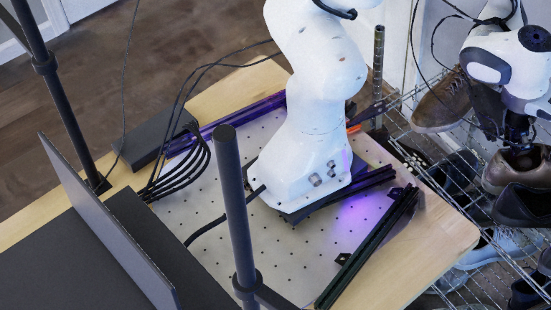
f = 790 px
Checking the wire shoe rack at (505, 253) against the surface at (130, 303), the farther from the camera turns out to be the wire shoe rack at (505, 253).
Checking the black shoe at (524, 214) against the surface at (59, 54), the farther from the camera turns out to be the surface at (59, 54).
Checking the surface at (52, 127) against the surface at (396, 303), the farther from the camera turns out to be the surface at (52, 127).
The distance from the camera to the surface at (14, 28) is 143 cm.
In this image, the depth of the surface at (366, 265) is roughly 153 cm.
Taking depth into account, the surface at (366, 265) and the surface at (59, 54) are 182 cm apart.
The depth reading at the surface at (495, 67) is 153 cm.
